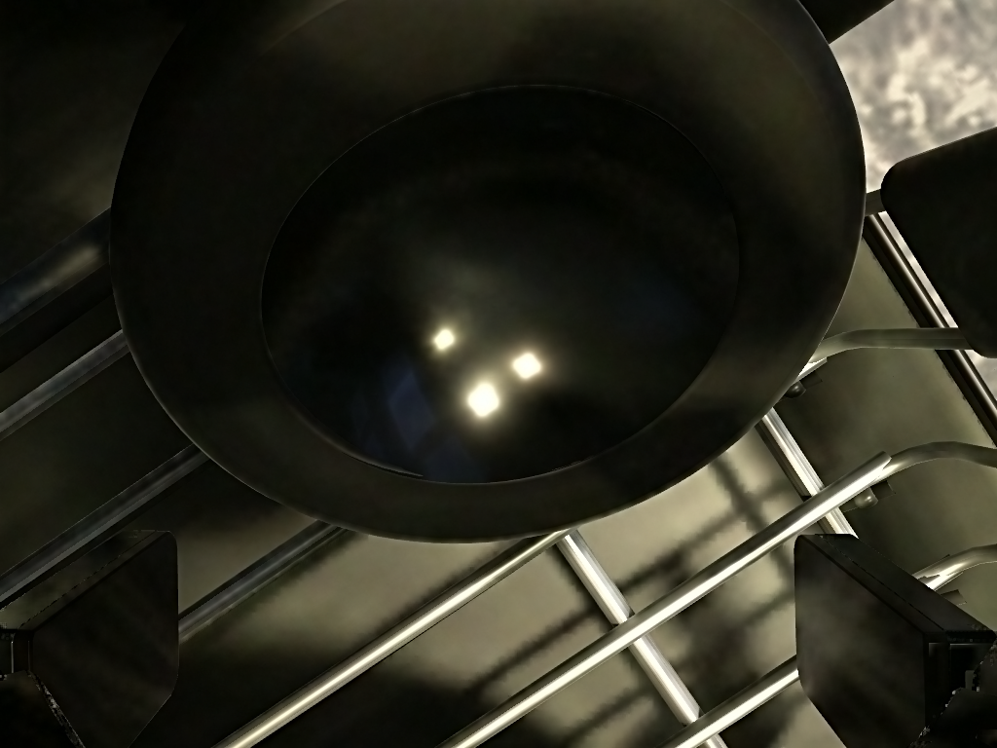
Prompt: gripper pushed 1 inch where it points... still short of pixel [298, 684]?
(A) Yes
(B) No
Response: (A)

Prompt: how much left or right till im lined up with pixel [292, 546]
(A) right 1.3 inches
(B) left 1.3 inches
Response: (B)

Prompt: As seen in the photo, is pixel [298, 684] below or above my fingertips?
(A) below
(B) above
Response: (A)

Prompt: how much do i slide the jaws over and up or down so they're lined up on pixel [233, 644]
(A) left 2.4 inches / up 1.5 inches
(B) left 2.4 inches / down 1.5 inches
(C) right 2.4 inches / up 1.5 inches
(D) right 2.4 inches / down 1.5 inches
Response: (B)

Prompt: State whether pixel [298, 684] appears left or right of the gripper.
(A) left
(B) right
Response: (A)

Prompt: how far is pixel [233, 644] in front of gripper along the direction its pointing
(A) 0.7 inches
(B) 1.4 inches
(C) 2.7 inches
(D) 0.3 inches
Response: (C)

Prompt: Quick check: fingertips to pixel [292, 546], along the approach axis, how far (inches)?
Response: 0.7 inches

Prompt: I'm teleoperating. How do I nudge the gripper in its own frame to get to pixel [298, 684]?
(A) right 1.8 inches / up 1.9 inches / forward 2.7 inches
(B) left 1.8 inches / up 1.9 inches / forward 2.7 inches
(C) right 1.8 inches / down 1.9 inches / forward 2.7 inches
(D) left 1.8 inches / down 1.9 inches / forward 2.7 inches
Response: (D)

